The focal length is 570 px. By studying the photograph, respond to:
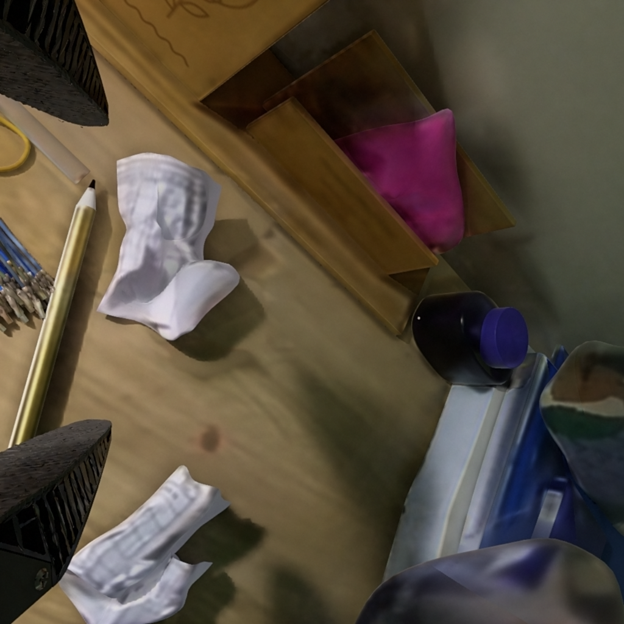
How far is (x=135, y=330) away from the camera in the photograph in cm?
26.7

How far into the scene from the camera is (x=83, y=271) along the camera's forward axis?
25.5 centimetres

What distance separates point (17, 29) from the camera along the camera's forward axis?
4.82 inches

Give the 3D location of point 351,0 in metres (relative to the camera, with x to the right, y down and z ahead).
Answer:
(0.019, -0.153, 0.278)

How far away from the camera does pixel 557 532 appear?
14.57 inches

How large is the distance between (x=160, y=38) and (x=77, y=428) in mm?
187

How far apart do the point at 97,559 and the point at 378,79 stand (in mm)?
244

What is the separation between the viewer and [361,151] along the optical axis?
296 mm

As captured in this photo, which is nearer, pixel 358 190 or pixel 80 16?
pixel 80 16

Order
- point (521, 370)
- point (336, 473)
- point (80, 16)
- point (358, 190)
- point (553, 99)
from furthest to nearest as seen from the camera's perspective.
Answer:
point (521, 370)
point (336, 473)
point (358, 190)
point (553, 99)
point (80, 16)

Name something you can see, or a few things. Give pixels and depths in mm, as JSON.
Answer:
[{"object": "crumpled white paper", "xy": [161, 255], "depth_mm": 260}, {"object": "black ink bottle", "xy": [434, 332], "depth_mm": 371}, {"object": "translucent strip", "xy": [26, 119], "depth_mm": 236}]

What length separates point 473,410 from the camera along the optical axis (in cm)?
38.2

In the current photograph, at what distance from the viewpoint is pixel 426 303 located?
387mm

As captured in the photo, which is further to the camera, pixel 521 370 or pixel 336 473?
pixel 521 370

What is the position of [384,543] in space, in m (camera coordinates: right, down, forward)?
(0.046, 0.147, 0.358)

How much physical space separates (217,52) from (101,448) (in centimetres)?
18.2

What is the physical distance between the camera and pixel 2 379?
0.231 metres

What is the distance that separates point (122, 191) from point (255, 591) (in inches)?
8.40
